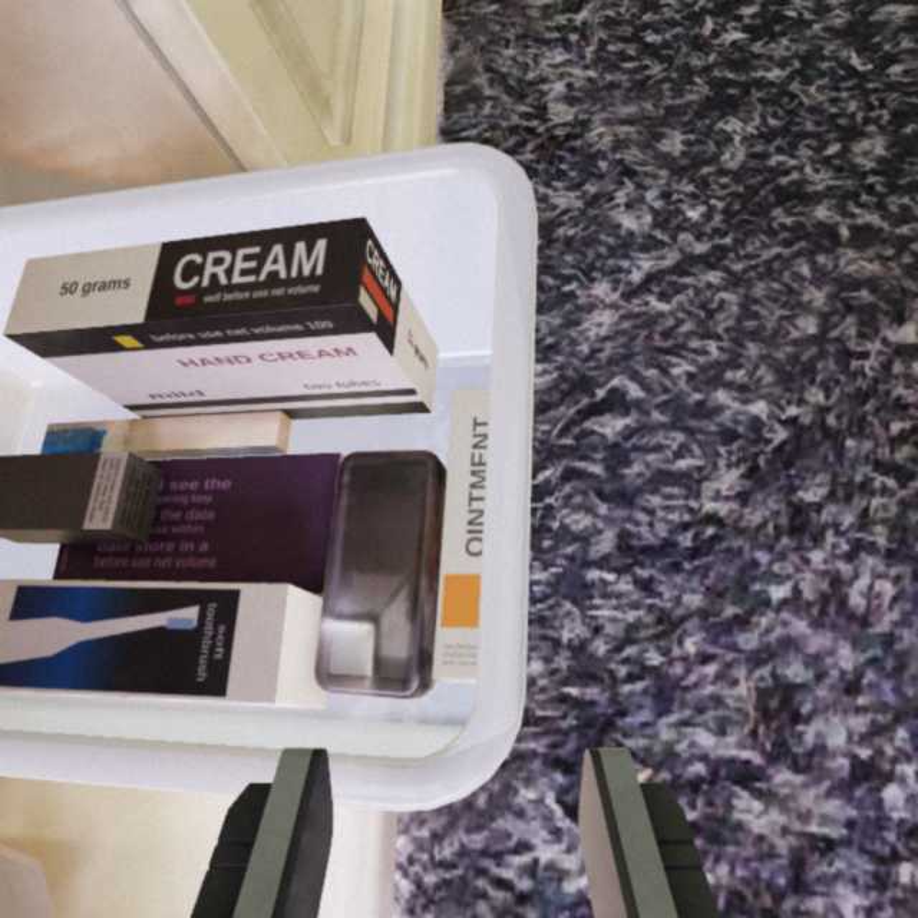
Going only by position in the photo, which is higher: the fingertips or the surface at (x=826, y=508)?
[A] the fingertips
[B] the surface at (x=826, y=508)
[B]
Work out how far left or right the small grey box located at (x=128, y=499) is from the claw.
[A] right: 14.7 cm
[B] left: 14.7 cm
[B]
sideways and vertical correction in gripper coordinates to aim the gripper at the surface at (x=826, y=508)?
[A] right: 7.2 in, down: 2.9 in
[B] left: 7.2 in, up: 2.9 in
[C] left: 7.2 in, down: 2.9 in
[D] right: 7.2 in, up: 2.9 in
[A]
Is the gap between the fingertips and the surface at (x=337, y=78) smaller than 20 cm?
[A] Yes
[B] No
[B]
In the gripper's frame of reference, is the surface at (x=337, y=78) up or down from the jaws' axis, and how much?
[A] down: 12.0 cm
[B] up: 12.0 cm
[B]
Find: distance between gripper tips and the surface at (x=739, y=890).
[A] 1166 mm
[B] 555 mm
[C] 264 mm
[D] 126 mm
[C]
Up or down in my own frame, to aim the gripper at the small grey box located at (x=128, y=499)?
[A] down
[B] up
[A]
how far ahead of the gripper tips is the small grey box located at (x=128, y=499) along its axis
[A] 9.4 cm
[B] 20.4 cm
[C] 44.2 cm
[B]
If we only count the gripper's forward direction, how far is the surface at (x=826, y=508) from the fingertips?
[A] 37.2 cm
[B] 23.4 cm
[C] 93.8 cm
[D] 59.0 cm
[B]
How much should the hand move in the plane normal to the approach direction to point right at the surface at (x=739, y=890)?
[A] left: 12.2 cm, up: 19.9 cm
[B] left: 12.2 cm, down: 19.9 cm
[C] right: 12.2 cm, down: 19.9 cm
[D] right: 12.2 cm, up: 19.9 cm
[C]
